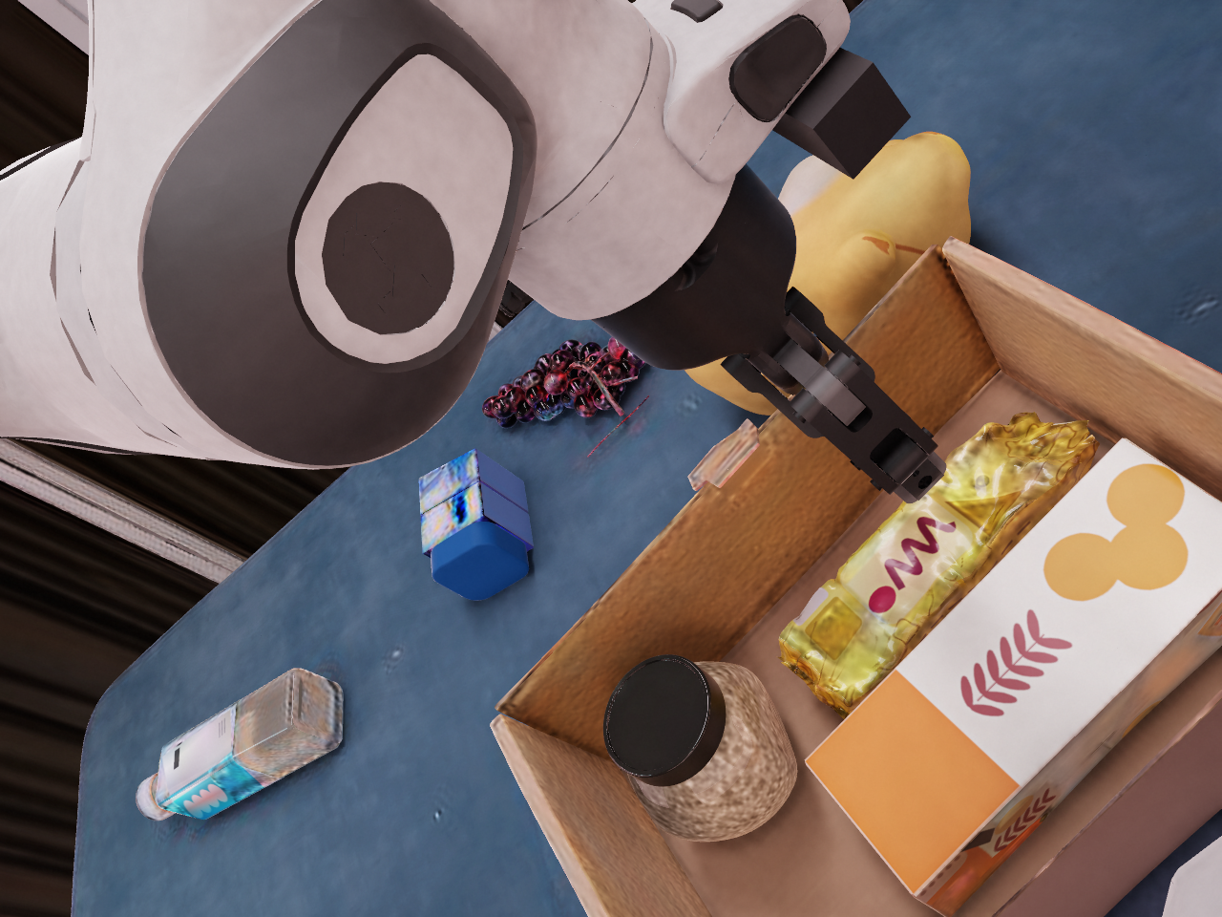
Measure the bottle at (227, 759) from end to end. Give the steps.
Actual size ~ 17.7 cm
Edges: (155, 802), (342, 691)
Apparent size = sqrt((342 - 155)**2 + (802 - 691)**2) = 217 px
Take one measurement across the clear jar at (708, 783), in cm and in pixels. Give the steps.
Actual size ~ 9.2 cm
Edges: (676, 837), (765, 689)
Apparent size = sqrt((765 - 676)**2 + (837 - 689)**2) = 173 px
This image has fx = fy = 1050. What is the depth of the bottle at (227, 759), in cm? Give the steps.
Distance from the camera = focal length * actual size / apparent size = 1050 * 17.7 / 217 = 85.6 cm
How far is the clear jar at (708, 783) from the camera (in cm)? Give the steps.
Distance from the camera = focal length * actual size / apparent size = 1050 * 9.2 / 173 = 55.8 cm
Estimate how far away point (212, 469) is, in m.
1.35
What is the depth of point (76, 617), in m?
1.30
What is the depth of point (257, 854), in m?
0.83
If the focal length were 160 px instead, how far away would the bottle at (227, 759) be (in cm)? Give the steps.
Distance from the camera = focal length * actual size / apparent size = 160 * 17.7 / 217 = 13.1 cm
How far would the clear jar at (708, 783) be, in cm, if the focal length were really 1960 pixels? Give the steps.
Distance from the camera = focal length * actual size / apparent size = 1960 * 9.2 / 173 = 104.2 cm
